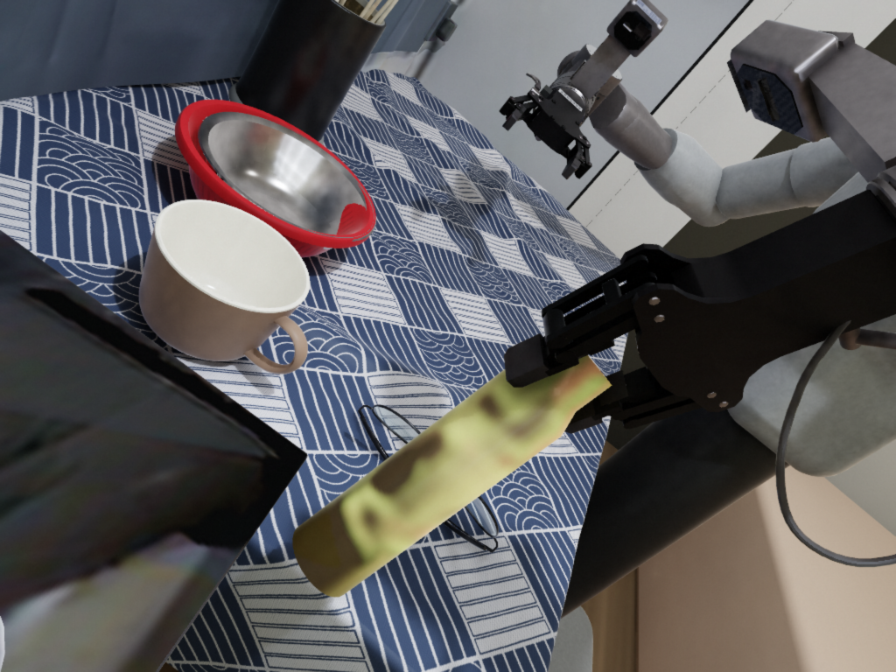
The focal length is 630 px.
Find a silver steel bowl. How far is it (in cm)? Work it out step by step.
Location: (234, 154)
Opposite edges: (201, 121), (342, 210)
Span in the image = sqrt((342 - 201)^2 + (210 - 121)^2) = 167 px
True span ≈ 15.2 cm
Depth = focal length * true span / span in the image = 630 * 15.2 / 167 = 57.3 cm
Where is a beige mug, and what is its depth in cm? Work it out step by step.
Location: (213, 306)
Opposite edges: (143, 267), (304, 299)
Span in the image = sqrt((304 - 143)^2 + (299 - 267)^2) = 164 px
True span ≈ 9.9 cm
Depth = focal length * true span / span in the image = 630 * 9.9 / 164 = 38.0 cm
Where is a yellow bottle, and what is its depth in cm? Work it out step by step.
Location: (506, 434)
Opposite edges: (301, 571), (592, 359)
Span in the image = sqrt((592 - 301)^2 + (571 - 359)^2) = 360 px
True span ≈ 16.4 cm
Depth = focal length * true span / span in the image = 630 * 16.4 / 360 = 28.7 cm
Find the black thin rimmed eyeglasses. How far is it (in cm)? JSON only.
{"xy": [381, 413], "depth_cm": 47.0}
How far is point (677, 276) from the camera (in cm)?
24.6
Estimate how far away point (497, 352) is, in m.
0.681
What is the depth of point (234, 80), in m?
0.749
